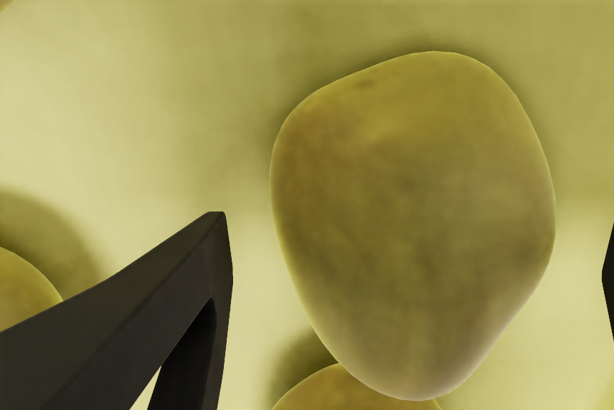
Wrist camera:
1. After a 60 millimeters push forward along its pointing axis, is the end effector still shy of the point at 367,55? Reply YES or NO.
NO
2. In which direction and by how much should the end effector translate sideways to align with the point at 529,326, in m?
Close to 0.03 meters right.
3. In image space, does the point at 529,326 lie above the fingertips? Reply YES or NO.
NO.
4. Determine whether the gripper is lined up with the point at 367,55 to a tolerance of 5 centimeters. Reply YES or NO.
YES
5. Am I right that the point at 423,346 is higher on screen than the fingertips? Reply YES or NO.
NO.
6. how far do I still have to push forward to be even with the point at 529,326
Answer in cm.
3 centimeters in the pointing direction.
